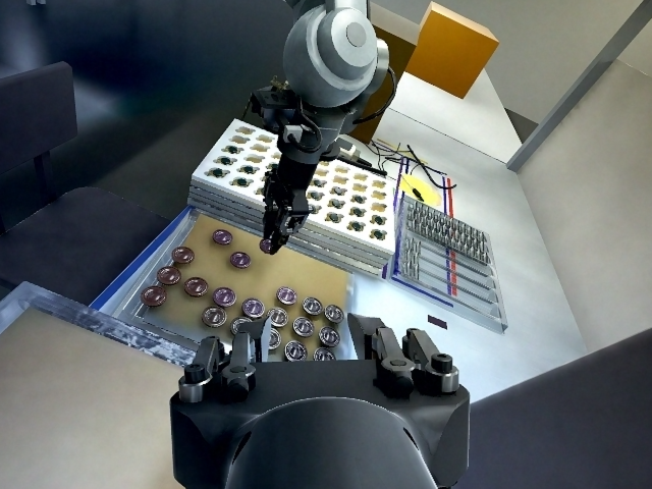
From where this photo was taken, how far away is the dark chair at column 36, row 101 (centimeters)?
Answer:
about 69.6cm
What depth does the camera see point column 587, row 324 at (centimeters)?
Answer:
about 85.5cm
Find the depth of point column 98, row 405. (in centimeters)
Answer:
about 30.1cm
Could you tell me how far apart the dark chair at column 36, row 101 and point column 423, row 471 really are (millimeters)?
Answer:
about 928mm
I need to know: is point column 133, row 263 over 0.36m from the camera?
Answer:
yep
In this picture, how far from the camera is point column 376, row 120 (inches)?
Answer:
about 43.5in
